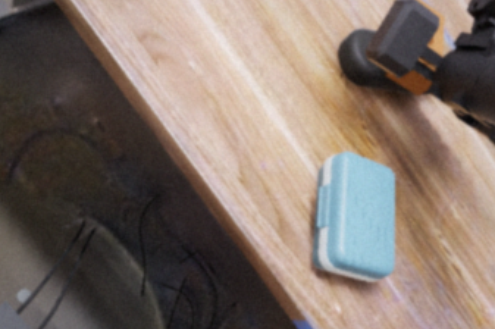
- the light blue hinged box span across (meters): 0.082
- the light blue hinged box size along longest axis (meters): 0.121
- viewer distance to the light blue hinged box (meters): 0.465
